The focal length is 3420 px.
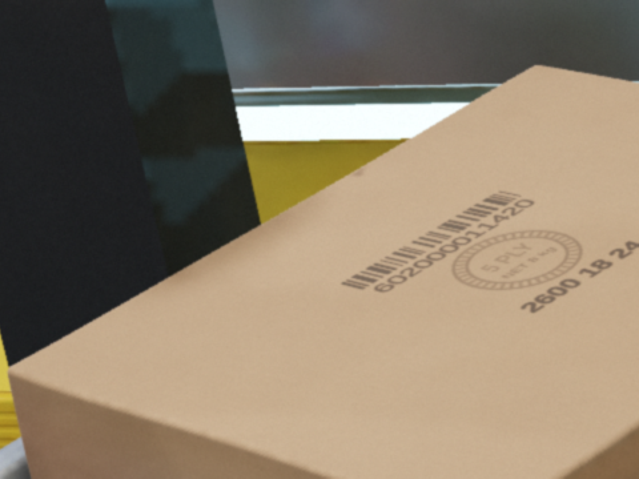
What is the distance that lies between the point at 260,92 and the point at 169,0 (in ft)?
3.751

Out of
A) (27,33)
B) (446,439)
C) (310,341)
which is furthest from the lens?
(27,33)

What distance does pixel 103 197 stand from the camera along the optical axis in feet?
7.385

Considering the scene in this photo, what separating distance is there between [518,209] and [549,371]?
0.637 feet

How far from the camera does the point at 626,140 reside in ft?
6.249

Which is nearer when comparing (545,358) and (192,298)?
(545,358)

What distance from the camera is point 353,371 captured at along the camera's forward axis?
1.706 metres

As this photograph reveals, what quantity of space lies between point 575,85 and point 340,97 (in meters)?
1.387

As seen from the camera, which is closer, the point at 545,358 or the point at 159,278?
the point at 545,358

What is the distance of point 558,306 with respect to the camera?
5.672 feet

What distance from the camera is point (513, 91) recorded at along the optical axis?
6.554ft

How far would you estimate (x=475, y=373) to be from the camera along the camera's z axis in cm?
168.1

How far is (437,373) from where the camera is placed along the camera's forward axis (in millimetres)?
1688

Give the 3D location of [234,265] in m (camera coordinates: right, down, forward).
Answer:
(-0.046, 0.014, 1.846)

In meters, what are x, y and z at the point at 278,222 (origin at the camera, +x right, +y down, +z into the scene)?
(-0.022, -0.009, 1.887)

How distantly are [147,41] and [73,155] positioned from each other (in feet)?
0.292

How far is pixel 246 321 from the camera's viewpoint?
5.843ft

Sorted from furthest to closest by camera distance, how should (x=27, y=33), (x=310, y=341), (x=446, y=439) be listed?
(x=27, y=33)
(x=310, y=341)
(x=446, y=439)

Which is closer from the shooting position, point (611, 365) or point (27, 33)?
point (611, 365)

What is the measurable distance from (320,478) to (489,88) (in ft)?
5.598

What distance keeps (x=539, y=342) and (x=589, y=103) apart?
0.298 m

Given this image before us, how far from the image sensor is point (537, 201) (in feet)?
6.070

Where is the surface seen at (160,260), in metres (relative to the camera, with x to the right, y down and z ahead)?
(-0.105, 0.014, 2.255)
